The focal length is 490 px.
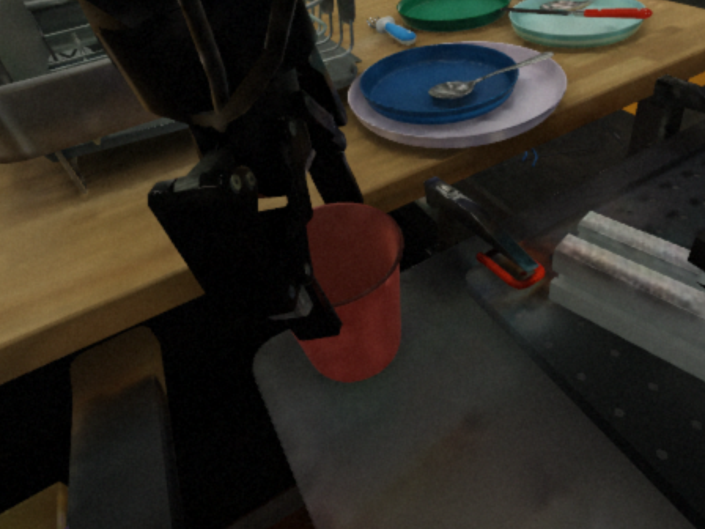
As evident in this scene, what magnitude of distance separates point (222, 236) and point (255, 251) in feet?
0.04

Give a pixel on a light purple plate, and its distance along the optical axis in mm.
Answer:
(538, 92), 521 mm

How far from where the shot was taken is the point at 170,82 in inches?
6.67

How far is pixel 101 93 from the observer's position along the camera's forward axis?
0.47 m

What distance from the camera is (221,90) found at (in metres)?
0.13

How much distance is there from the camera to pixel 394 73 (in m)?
0.61

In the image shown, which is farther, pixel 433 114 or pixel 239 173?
pixel 433 114

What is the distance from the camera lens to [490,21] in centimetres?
69.3

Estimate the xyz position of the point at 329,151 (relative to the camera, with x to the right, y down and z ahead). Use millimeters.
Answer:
(-11, -64, 275)

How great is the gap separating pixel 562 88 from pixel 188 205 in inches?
18.28

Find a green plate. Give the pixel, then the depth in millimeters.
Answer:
(438, 0), 813 millimeters

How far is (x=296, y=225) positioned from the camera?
0.20 metres

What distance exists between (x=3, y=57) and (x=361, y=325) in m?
0.42

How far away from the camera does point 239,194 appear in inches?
6.52

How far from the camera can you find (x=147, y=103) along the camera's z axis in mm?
185

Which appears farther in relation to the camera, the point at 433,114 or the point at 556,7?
the point at 556,7

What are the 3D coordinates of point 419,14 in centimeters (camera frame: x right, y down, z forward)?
(11.1, -41.4, 77.4)

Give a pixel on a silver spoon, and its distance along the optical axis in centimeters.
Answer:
[442,90], 54.7 centimeters

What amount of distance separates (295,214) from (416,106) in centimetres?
38.9

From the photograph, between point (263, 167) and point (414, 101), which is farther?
point (414, 101)
